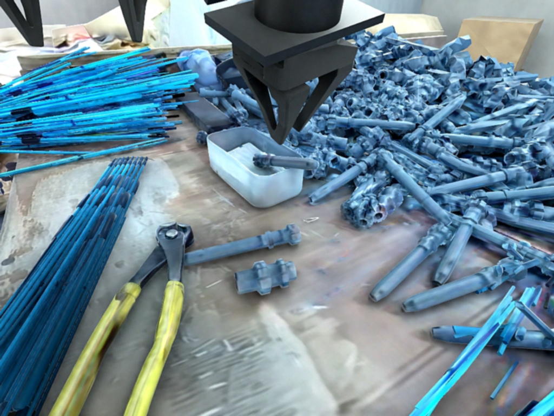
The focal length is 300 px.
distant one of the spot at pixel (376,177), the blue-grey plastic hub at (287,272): The spot at pixel (376,177).
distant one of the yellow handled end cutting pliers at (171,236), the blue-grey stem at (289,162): The blue-grey stem.
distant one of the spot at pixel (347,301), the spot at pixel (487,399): The spot at pixel (347,301).
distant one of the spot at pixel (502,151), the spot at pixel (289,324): The spot at pixel (502,151).
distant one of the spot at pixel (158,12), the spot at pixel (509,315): The spot at pixel (158,12).
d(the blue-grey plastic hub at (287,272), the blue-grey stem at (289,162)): 11.0 centimetres.
